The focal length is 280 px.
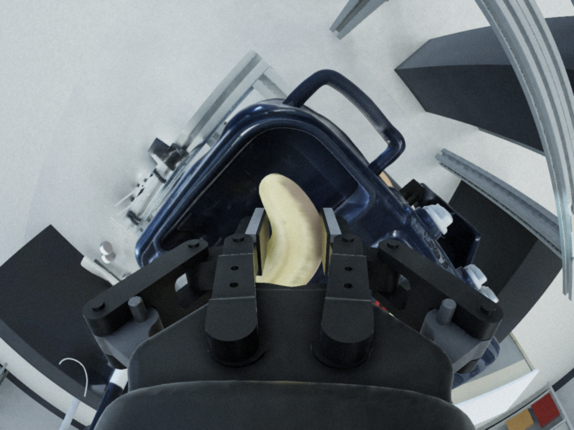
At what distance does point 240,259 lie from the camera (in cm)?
9.0

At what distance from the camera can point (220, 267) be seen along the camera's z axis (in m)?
0.09

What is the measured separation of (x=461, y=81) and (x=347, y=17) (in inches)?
9.53

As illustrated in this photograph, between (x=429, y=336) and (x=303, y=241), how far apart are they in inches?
3.03

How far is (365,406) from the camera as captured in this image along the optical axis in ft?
0.08

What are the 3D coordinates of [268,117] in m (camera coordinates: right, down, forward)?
(-0.011, -0.056, 0.154)

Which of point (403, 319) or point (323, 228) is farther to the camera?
point (323, 228)

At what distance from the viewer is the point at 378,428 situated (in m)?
0.02

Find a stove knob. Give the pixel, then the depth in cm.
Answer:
(479, 276), 21.7 cm

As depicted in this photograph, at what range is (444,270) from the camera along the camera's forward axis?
0.286 ft

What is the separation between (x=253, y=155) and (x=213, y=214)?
0.06 m

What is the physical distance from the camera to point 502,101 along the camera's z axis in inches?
11.20

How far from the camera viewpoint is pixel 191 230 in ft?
0.71

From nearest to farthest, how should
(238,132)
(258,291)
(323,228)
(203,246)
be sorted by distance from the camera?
(258,291) → (203,246) → (323,228) → (238,132)

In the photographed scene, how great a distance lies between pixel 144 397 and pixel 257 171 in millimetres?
176

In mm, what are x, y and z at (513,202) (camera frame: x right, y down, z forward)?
(408, -23, 384)

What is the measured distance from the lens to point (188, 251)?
10.4cm

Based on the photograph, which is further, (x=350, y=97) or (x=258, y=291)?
(x=350, y=97)
